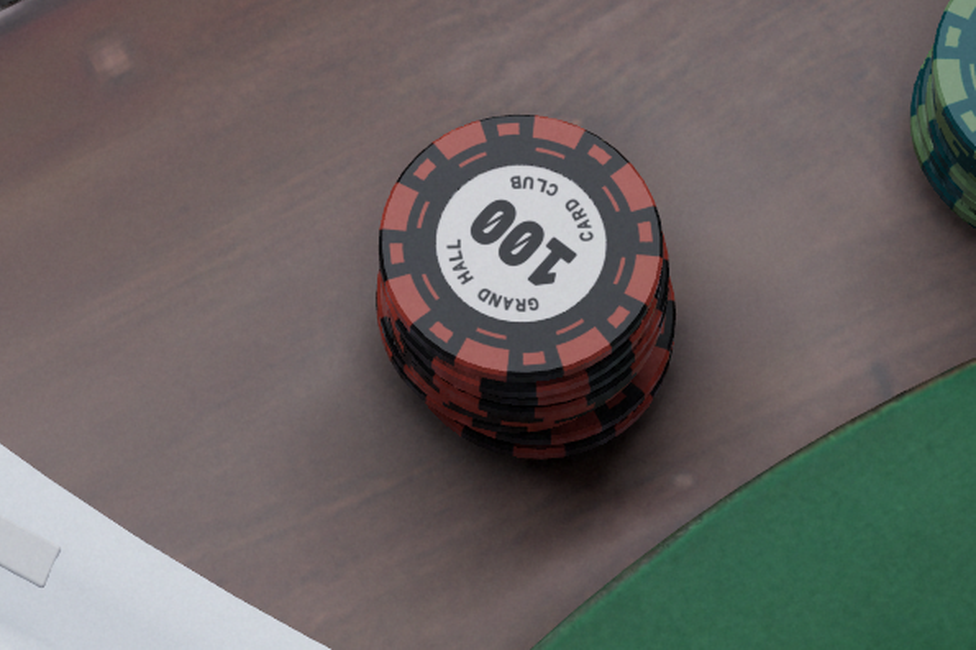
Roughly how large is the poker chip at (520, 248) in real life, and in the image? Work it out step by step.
Actual span ≈ 4.0 cm
Edges: (378, 248), (662, 248)
Span in the image = 662 − 378 = 284 px
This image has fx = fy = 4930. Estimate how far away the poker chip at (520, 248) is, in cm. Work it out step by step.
Distance = focal length × actual span / span in the image = 4930 × 4.0 / 284 = 69.4 cm
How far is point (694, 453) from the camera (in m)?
0.713
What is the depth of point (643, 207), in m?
0.690
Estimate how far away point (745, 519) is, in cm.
70.6
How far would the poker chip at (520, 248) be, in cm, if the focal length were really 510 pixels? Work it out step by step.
Distance = focal length × actual span / span in the image = 510 × 4.0 / 284 = 7.2 cm
